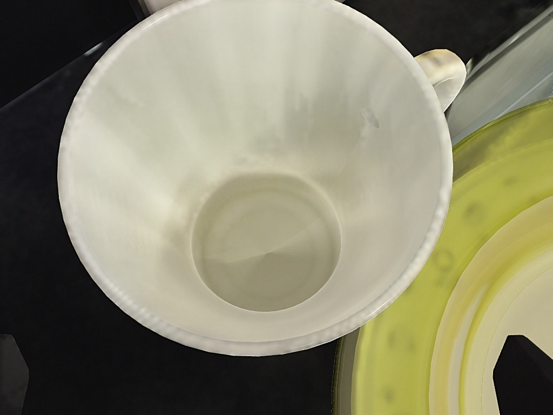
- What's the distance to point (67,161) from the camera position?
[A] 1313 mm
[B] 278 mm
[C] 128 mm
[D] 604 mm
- [C] 128 mm
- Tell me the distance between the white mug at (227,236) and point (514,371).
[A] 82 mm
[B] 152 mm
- [B] 152 mm
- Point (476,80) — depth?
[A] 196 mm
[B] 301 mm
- [B] 301 mm
